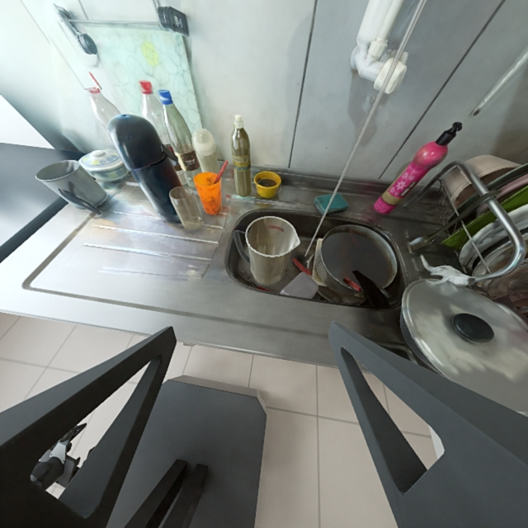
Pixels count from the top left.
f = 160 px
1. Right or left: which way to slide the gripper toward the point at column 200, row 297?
left
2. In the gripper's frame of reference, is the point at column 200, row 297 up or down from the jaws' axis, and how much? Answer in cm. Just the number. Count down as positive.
16.8
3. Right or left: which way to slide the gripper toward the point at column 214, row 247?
left
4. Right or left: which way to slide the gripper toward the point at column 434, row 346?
right
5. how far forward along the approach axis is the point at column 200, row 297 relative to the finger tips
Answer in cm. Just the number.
28.9
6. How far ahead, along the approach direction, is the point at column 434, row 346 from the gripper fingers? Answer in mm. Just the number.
122
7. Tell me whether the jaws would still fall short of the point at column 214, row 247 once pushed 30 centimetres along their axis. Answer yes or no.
yes
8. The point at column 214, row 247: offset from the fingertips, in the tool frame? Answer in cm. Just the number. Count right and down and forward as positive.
(-13.6, 6.7, 41.5)
